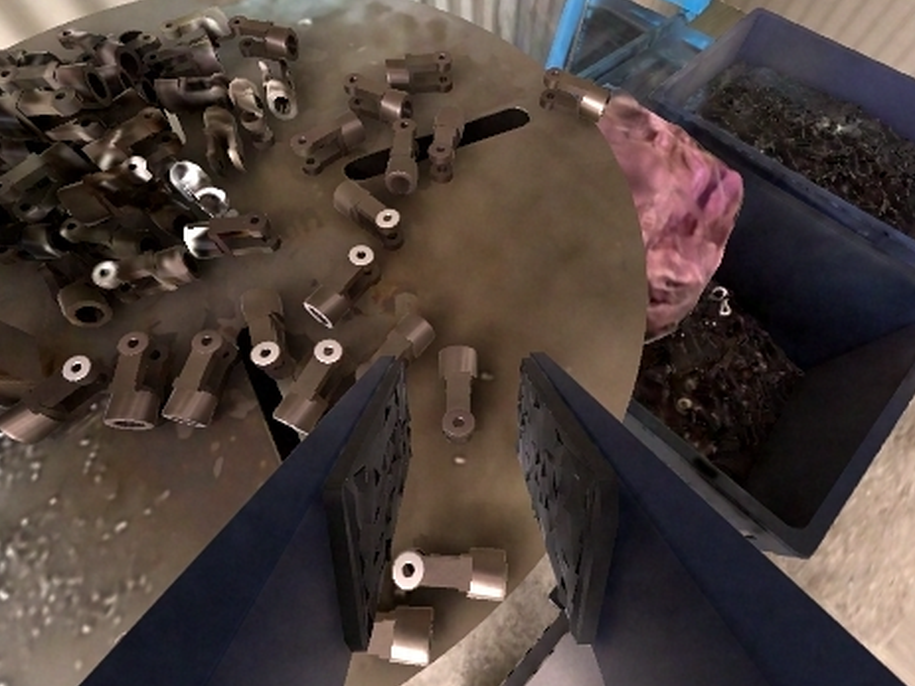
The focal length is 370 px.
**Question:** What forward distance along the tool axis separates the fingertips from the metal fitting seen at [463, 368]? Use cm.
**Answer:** 4cm

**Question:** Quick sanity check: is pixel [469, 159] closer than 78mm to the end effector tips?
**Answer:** nope

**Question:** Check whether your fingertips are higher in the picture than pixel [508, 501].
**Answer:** yep

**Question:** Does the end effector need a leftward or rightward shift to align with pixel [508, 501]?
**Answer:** right

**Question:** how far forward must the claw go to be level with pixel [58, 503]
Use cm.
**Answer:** 2cm

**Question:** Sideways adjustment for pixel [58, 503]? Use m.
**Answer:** left by 0.14m

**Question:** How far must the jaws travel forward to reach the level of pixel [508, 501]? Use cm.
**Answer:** 2cm

